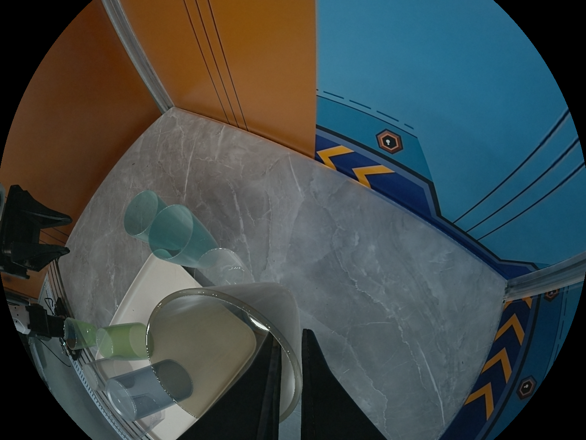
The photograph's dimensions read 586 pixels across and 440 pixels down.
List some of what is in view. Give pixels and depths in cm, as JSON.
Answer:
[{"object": "green glass", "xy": [129, 341], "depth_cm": 22.0}, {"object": "teal glass", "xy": [141, 224], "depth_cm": 29.4}]

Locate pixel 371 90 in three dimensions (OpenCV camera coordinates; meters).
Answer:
(0.107, -0.177, 0.226)

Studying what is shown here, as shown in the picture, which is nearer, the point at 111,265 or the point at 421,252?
the point at 421,252

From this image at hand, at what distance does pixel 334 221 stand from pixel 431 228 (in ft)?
0.651

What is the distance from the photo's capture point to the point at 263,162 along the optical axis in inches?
16.42

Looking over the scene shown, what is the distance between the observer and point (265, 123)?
0.428 m

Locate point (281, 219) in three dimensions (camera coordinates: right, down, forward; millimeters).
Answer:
(-21, 0, 360)

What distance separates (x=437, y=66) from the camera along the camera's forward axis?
0.141 m

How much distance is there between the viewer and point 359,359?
0.255 meters

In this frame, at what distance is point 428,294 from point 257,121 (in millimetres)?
503

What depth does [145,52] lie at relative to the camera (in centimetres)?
36.5

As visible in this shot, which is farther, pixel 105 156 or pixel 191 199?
pixel 105 156

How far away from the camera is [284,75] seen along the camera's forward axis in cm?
28.3

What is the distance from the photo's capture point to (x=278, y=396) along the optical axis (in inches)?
2.76

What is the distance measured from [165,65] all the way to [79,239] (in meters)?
0.586

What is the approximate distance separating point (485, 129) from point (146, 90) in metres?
0.888

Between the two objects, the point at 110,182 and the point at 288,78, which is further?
the point at 110,182

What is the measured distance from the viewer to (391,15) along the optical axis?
0.398ft
